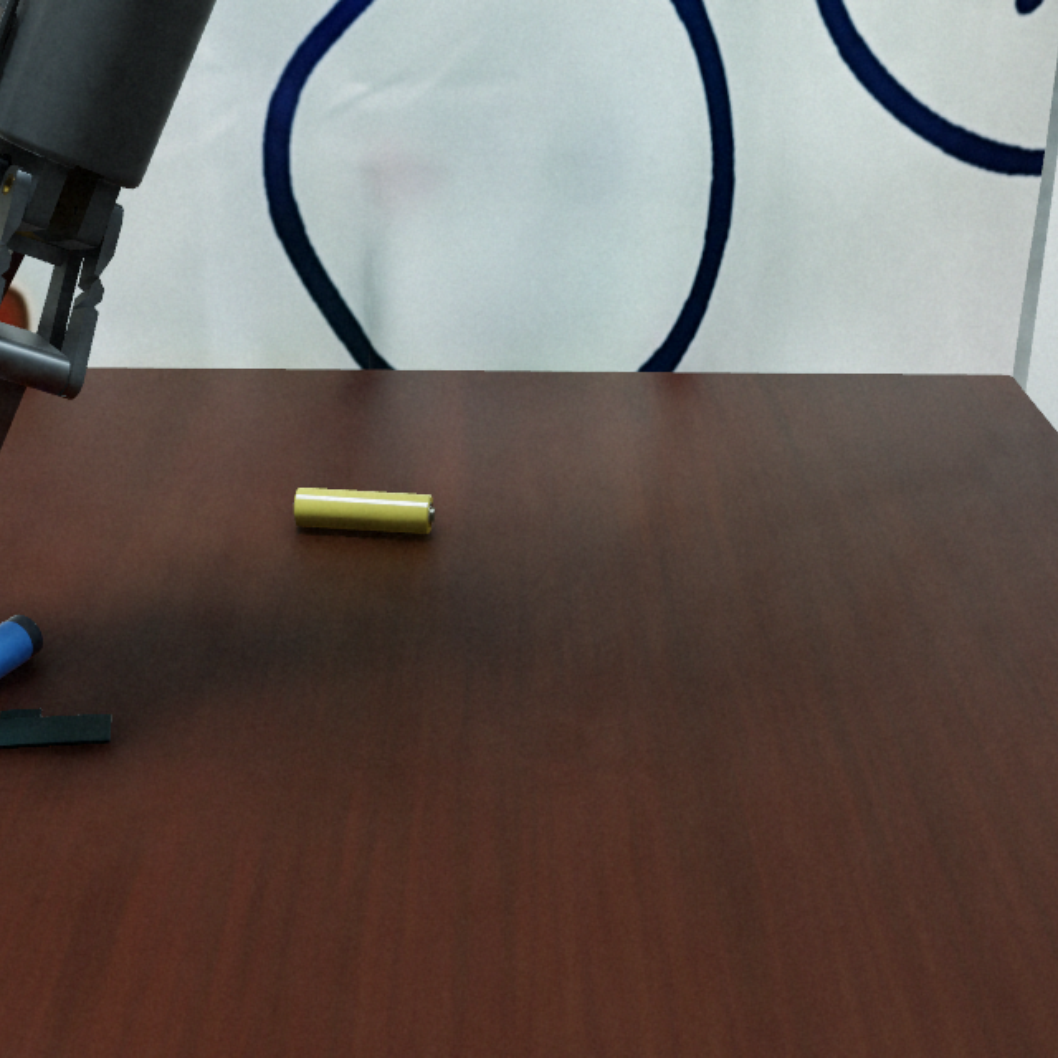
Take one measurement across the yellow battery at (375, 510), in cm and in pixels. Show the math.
Real span ≈ 5.0 cm
Edges: (294, 506), (434, 514)
Span in the image = sqrt((434 - 294)^2 + (514 - 506)^2) = 140 px
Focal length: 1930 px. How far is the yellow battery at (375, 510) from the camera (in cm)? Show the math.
Depth = focal length * real span / span in the image = 1930 * 5.0 / 140 = 68.9 cm
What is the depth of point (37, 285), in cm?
86.0
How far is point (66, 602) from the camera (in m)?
0.642
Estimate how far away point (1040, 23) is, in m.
0.781
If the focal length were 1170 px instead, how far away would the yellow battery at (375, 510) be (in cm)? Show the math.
Depth = focal length * real span / span in the image = 1170 * 5.0 / 140 = 41.8 cm
